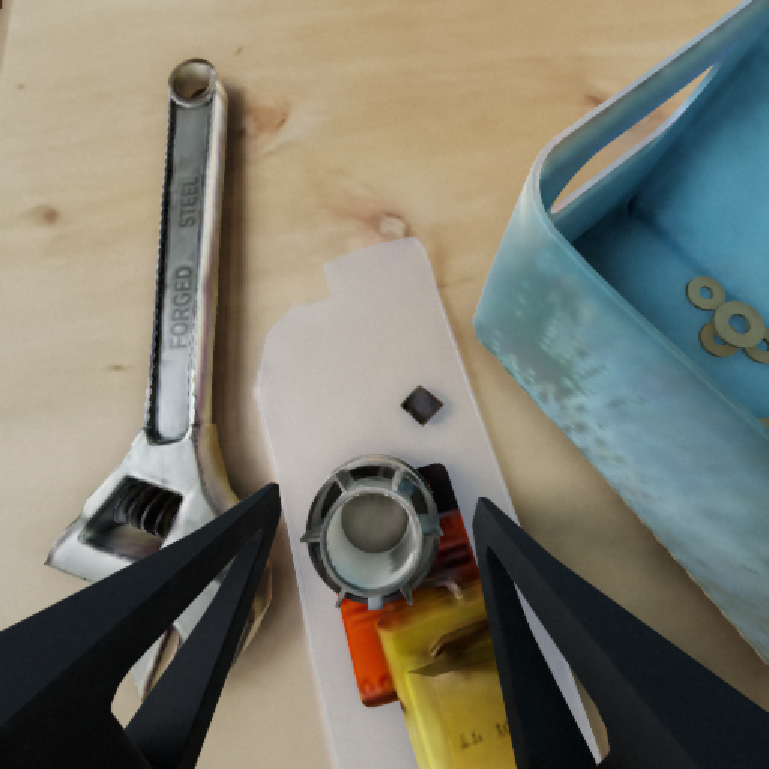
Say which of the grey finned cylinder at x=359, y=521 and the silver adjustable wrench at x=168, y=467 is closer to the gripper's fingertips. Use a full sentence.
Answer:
Of the two candidates, the grey finned cylinder at x=359, y=521 and the silver adjustable wrench at x=168, y=467, the one nearest the TCP is the grey finned cylinder.
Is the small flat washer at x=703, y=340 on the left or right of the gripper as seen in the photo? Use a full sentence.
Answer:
To line up with the small flat washer at x=703, y=340, the gripper must shift right.
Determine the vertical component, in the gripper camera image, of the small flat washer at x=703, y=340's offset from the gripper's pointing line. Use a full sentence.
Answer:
In the gripper's frame, the small flat washer at x=703, y=340 sits relative to its pointing line, up or down, at 0.046 metres up.
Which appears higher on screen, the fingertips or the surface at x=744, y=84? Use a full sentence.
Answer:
In the picture, the surface at x=744, y=84 appears higher than the fingertips.
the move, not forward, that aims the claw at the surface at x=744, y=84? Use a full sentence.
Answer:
To center the surface at x=744, y=84 on the tool axis, the gripper moves 0.126 metres to the right and 0.136 metres up.
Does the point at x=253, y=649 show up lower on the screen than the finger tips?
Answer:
Yes.
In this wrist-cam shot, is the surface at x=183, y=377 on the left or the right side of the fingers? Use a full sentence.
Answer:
To bring the tool in line with the surface at x=183, y=377, nudge it left.
